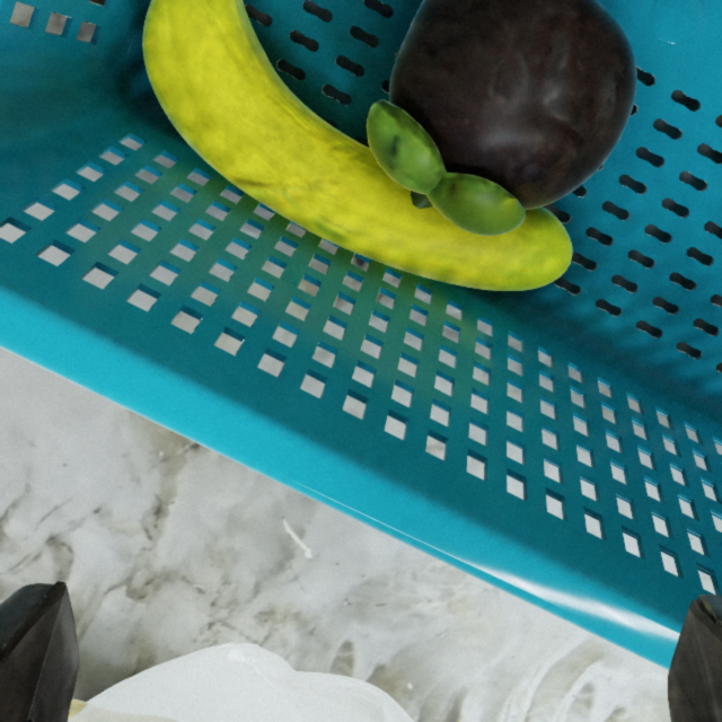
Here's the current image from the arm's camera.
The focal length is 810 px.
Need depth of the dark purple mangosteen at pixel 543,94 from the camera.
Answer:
188 mm
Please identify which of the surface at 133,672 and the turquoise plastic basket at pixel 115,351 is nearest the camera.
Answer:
the turquoise plastic basket at pixel 115,351
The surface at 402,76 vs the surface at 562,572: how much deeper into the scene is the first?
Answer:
27 mm
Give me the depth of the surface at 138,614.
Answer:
315 mm
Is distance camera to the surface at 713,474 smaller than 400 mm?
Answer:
yes
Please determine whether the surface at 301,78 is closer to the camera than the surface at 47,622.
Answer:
no
